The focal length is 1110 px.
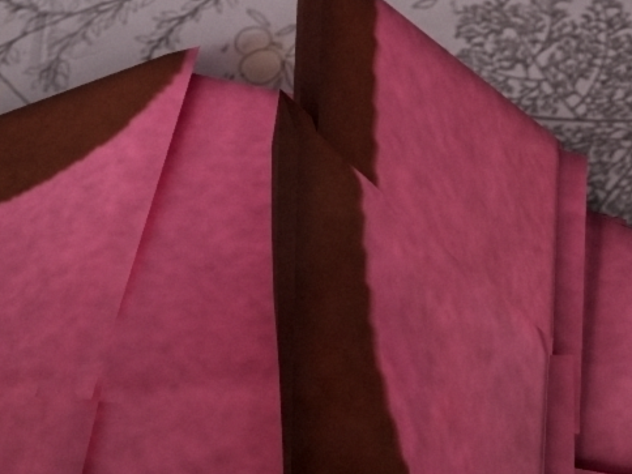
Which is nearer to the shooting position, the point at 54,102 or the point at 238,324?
the point at 238,324

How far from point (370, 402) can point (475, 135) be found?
0.070 m

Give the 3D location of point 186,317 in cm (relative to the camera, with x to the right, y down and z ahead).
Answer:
(-2.3, 1.4, 20.1)

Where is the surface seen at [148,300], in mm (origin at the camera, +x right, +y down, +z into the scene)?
(-30, 12, 204)

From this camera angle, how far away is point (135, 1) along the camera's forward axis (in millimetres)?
277

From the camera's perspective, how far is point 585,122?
0.787ft

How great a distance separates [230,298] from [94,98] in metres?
0.061

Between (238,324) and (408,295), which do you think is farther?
(238,324)

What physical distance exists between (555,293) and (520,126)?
0.030 m

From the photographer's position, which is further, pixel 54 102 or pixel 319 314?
pixel 54 102

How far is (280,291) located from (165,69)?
11.7 cm

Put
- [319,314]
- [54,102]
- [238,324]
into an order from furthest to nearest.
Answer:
[54,102] → [238,324] → [319,314]

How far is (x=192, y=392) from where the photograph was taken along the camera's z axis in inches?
7.59

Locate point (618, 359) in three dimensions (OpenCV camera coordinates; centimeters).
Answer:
(5.9, 2.4, 21.3)

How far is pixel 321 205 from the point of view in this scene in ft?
0.431

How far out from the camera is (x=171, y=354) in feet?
0.645

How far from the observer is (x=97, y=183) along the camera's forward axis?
0.221 m

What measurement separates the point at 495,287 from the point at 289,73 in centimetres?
10.6

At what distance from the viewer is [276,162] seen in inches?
5.14

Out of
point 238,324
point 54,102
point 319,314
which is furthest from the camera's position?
point 54,102

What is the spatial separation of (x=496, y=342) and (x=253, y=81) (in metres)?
0.117

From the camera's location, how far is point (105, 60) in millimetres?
272

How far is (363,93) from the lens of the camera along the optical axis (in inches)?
5.86
